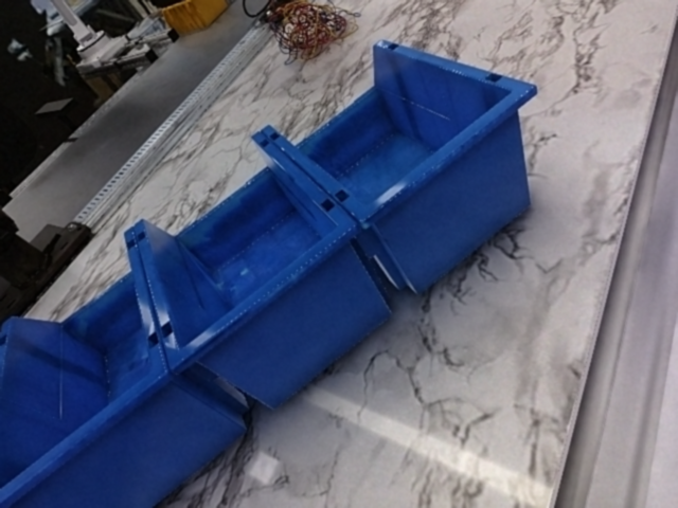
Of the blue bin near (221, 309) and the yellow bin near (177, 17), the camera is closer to the blue bin.
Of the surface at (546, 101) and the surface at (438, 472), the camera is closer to the surface at (438, 472).
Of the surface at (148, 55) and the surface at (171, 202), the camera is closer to the surface at (171, 202).
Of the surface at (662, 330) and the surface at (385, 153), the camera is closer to the surface at (662, 330).
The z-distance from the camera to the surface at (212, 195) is 63 cm.
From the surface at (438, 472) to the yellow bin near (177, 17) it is 139 cm.
